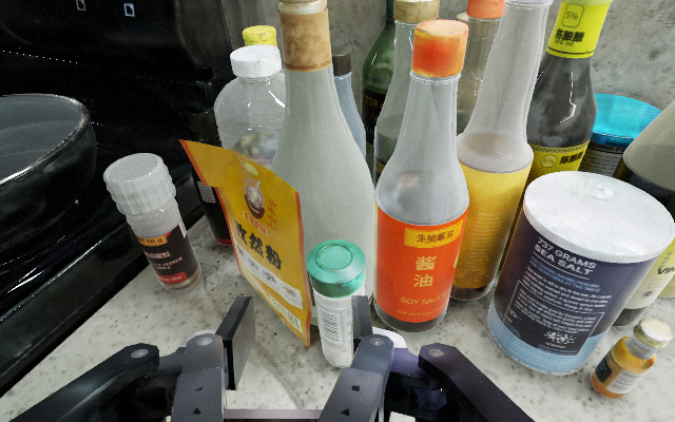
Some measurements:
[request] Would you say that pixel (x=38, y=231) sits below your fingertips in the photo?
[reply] no
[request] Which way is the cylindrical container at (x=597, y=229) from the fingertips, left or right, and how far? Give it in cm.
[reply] 17.6 centimetres to the right
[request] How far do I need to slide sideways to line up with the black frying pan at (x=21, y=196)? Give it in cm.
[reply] 26.4 centimetres to the left
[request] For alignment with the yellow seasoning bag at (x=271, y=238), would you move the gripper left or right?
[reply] left
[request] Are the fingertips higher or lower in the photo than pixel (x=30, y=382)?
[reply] higher
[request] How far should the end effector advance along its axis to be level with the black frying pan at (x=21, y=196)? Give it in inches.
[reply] about 6.8 inches
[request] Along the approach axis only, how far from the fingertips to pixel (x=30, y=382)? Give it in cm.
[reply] about 12.5 centimetres
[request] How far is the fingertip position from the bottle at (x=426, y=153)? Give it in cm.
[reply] about 12.7 centimetres
